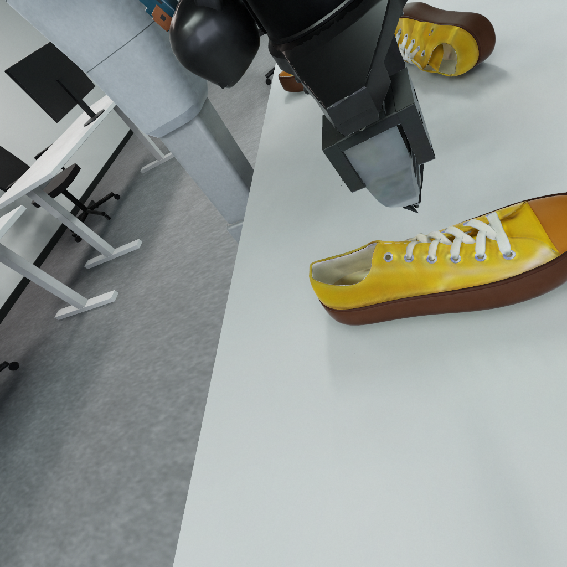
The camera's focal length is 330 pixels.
> From the spot at (102,549), how far is the yellow sneaker at (459,278)? Use cm.
Looks like 151.7 centimetres.
> By what amount is the spot at (102,549) deeper than the spot at (386,243)? Use cm.
Something like 88.5 centimetres.
> The spot at (186,427) vs the yellow sneaker at (459,278), which is nearer the lens?
The yellow sneaker at (459,278) is in front.
